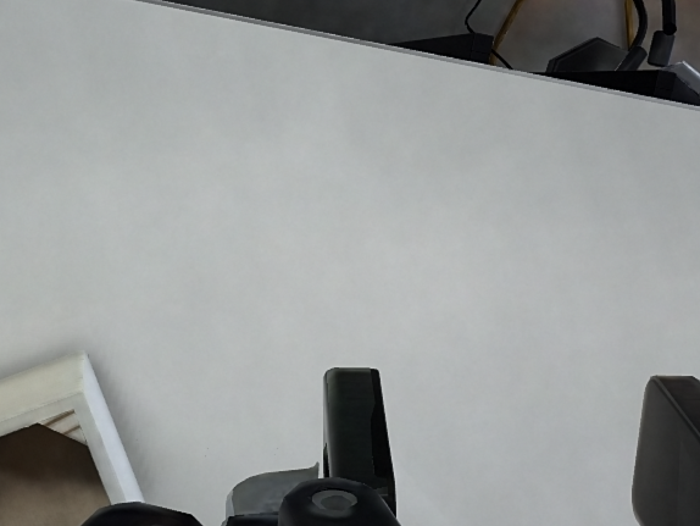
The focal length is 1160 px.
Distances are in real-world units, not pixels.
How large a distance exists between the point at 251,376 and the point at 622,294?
0.157 metres

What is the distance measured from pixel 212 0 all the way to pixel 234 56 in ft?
2.845

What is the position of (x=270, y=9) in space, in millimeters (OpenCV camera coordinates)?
(-89, -281, 1284)

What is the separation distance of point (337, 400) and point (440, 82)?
1.038 feet

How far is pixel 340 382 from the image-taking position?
6.22 inches

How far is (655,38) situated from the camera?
0.862m

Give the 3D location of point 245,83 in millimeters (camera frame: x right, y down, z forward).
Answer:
(-39, -68, 438)

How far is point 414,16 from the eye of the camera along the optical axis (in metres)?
1.320

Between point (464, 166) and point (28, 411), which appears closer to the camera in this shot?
point (28, 411)

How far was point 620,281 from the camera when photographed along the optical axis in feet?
1.584

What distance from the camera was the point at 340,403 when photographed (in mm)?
152

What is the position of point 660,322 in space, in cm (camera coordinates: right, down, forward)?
(13.0, 2.5, 48.9)

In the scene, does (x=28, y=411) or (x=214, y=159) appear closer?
(x=28, y=411)

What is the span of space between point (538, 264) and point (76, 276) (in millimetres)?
183

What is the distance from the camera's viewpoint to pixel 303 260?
45.3 cm

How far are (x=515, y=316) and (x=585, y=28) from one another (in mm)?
961

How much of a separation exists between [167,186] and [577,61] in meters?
0.580

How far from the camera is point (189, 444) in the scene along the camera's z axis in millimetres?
454

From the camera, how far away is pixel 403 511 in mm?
478

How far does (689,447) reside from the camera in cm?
15.1
